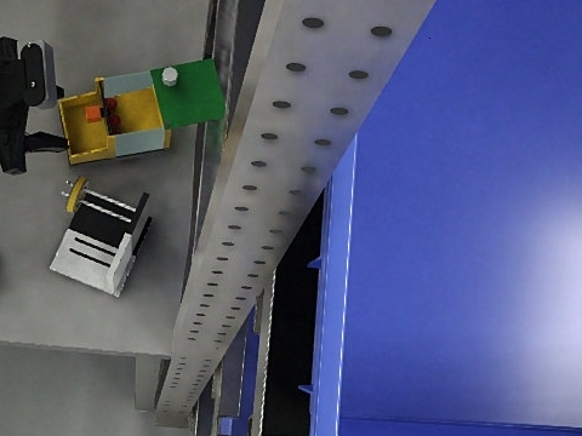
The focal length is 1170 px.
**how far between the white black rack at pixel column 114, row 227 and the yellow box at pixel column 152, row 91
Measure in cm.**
18.5 cm

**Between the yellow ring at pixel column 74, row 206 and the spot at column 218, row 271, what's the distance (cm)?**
51.7 cm

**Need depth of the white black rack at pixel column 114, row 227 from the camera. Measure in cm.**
152.2 cm

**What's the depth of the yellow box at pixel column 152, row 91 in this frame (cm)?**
154.2 cm

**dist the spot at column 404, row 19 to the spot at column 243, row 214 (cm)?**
33.1 cm

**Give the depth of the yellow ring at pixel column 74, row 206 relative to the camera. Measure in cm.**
144.5 cm

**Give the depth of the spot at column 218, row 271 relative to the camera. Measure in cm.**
97.5 cm

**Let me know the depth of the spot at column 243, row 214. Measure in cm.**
80.1 cm

